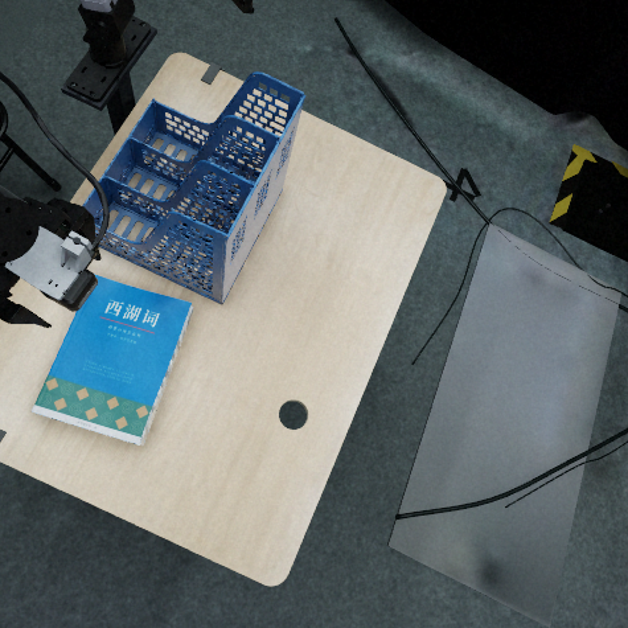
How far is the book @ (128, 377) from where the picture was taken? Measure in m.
0.9 m
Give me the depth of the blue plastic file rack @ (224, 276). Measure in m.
0.9 m
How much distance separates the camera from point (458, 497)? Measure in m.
1.5 m
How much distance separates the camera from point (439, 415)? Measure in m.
1.6 m
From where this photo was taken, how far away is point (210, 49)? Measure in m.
1.8 m
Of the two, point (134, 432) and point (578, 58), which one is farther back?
point (578, 58)
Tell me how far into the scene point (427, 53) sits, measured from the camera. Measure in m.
2.0 m
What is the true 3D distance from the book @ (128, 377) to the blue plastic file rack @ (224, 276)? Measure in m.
0.2 m
